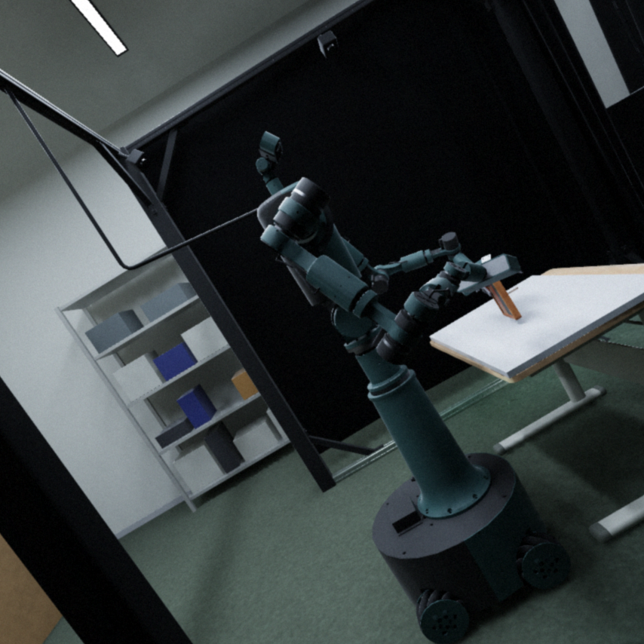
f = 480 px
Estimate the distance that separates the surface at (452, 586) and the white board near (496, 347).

Straight line: 0.69 meters.

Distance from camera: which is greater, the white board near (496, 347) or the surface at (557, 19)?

That would be the surface at (557, 19).

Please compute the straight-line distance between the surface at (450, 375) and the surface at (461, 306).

I'd say 0.42 meters.

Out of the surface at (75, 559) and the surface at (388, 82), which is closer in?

Going with the surface at (75, 559).

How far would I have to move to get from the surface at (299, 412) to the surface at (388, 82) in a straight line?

Roughly 1.87 meters.

